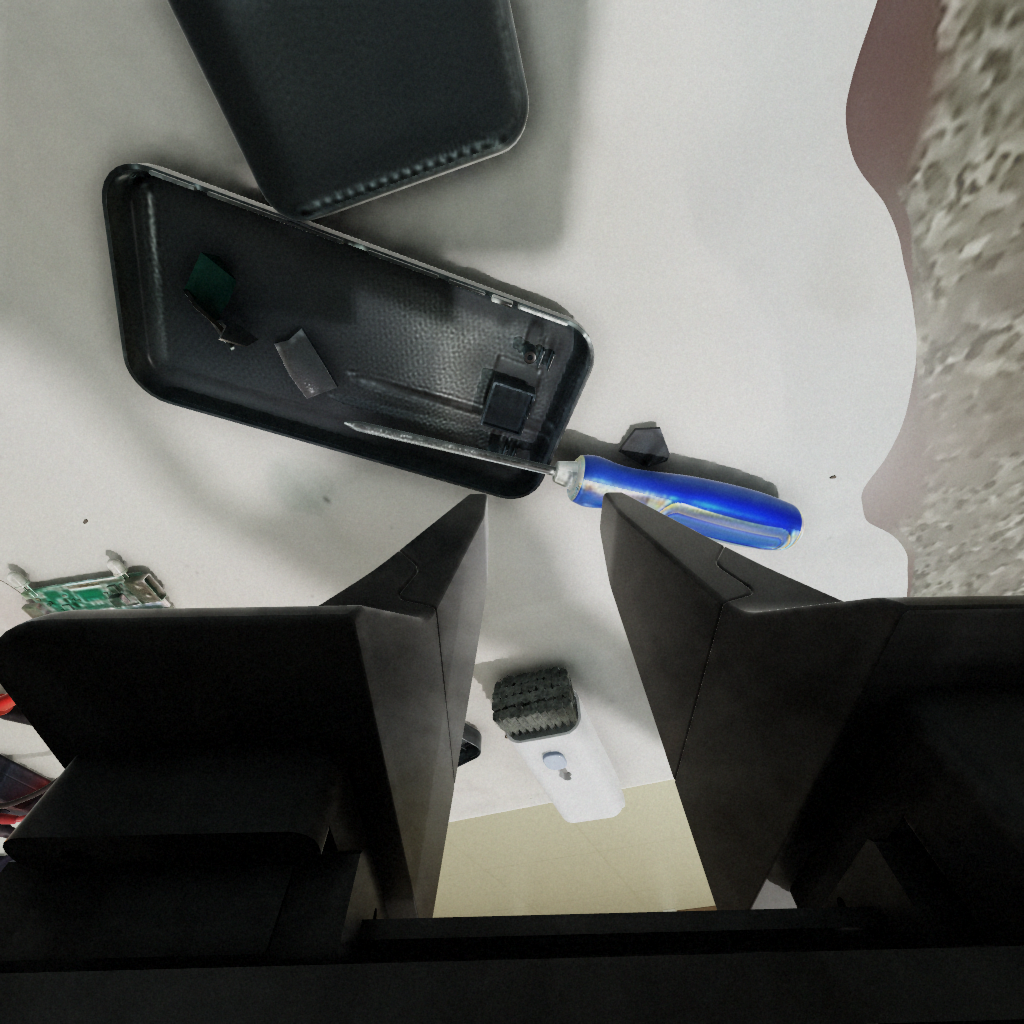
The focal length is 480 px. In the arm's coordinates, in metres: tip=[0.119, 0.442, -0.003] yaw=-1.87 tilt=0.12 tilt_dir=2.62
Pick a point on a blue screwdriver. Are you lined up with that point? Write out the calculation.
Blue screwdriver: at (753, 512)
Going straight down, the gripper lands at: (534, 399)
Gap right in the picture ≈ 0.080 m
Gap up in the picture ≈ -0.036 m
Picture right, in the arm's axes = (cos(yaw), sin(yaw)) = (cos(-1.87), sin(-1.87)) = (-0.295, -0.956)
Picture up, in the arm's axes = (-sin(yaw), cos(yaw)) = (0.956, -0.295)
Move = gap right · picture right + gap up · picture up = 0.080 · (-0.295, -0.956) + (-0.036) · (0.956, -0.295) = (-0.058, -0.066) m
Target = tip + move = (0.119, 0.442) + (-0.058, -0.066) = (0.061, 0.376) m
Distance to move = √((-0.058)² + (-0.066)²) = 0.088 m
Lined up (within 0.02 m)? 0.088 ≥ 0.02, so no
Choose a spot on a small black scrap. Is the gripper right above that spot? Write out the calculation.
Small black scrap: at (642, 450)
Going straight down, the gripper lands at: (534, 399)
Gap right in the picture ≈ 0.041 m
Gap up in the picture ≈ -0.020 m
Picture right, in the arm's axes = (cos(yaw), sin(yaw)) = (cos(-1.87), sin(-1.87)) = (-0.295, -0.956)
Picture up, in the arm's axes = (-sin(yaw), cos(yaw)) = (0.956, -0.295)
Move = gap right · picture right + gap up · picture up = 0.041 · (-0.295, -0.956) + (-0.020) · (0.956, -0.295) = (-0.031, -0.033) m
Target = tip + move = (0.119, 0.442) + (-0.031, -0.033) = (0.088, 0.409) m
Distance to move = √((-0.031)² + (-0.033)²) = 0.045 m
Lined up (within 0.02 m)? 0.045 ≥ 0.02, so no
